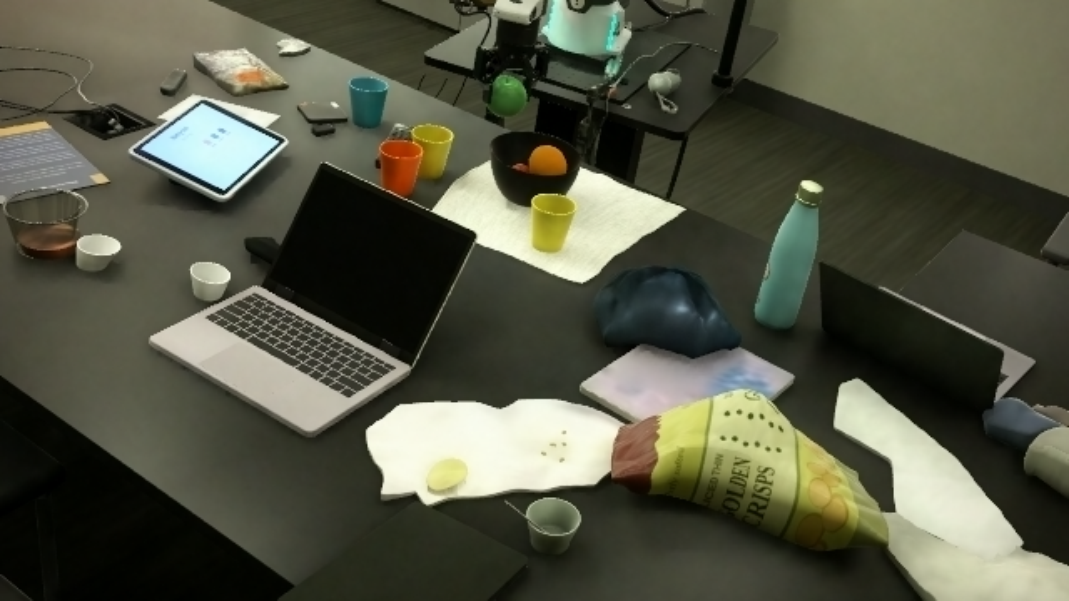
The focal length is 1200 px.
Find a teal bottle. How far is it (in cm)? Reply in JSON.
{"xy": [777, 303], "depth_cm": 194.1}
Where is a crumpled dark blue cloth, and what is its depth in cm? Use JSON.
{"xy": [670, 299], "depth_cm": 182.5}
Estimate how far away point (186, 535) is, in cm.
240.4
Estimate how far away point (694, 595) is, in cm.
143.0
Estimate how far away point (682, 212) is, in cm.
229.2
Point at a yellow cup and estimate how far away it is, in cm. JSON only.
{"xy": [543, 221], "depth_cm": 204.1}
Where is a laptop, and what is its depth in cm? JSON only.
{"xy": [894, 326], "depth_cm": 182.0}
